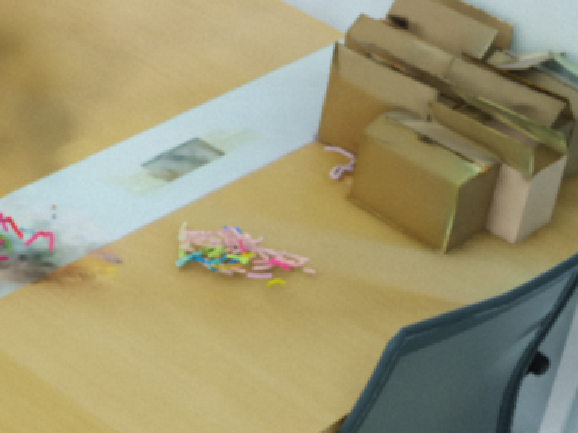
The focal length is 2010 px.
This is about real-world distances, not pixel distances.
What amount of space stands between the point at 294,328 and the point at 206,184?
39.9 cm

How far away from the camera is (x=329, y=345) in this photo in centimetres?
307.7

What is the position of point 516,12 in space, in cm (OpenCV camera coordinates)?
(41.0, -36.8, 364.2)

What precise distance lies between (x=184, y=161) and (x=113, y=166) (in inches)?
5.26

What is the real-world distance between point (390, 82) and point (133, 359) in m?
0.755

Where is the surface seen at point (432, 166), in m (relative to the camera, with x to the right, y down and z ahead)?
(0.234, -0.082, 3.284)

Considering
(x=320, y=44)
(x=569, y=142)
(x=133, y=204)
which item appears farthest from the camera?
(x=320, y=44)

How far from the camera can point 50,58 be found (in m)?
3.654

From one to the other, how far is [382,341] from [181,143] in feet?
1.947

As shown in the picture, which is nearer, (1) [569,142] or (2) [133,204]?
(2) [133,204]

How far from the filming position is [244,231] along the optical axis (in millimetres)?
3294

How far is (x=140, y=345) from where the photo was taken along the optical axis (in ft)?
9.845

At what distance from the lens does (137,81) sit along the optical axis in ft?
11.931

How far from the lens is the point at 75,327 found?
301.1 centimetres

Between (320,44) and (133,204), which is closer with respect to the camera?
(133,204)

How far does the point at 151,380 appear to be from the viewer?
2.937 m

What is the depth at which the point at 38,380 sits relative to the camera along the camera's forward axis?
9.497ft
